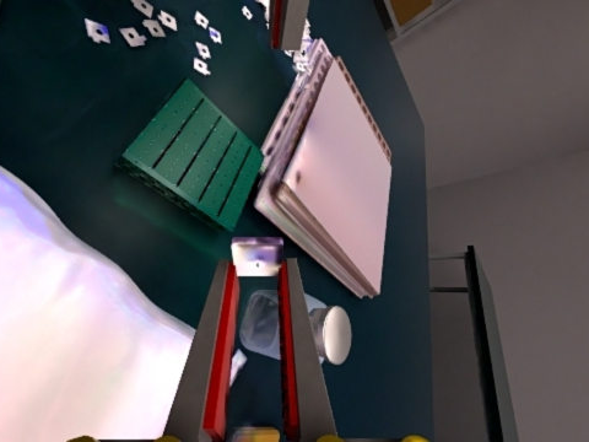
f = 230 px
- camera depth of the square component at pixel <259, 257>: 9.7 cm.
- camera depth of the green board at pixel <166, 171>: 19.7 cm.
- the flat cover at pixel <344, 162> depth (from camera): 45.4 cm.
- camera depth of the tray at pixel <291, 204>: 31.4 cm.
